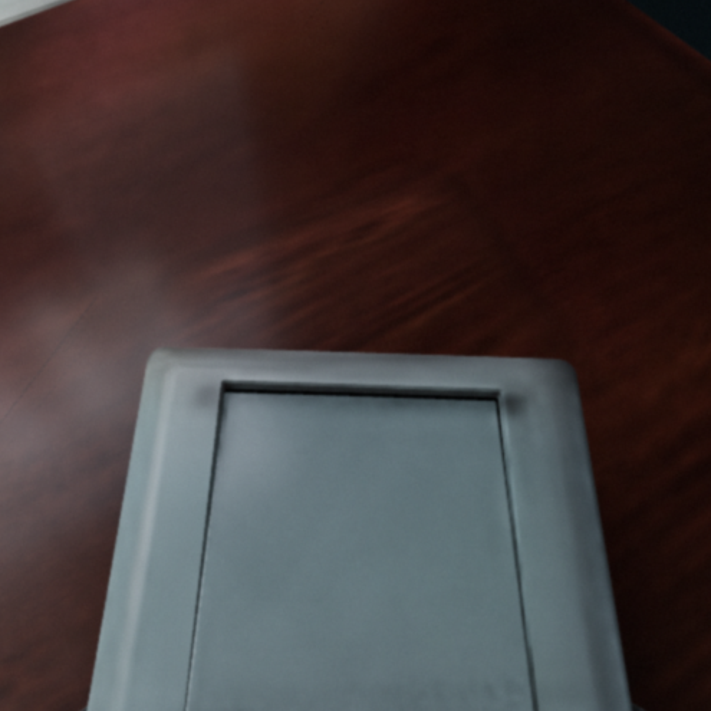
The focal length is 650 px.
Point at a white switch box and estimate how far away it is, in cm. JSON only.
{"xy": [435, 530], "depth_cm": 11.2}
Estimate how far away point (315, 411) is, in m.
0.124
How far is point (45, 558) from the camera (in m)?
0.170
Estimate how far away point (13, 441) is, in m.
0.184
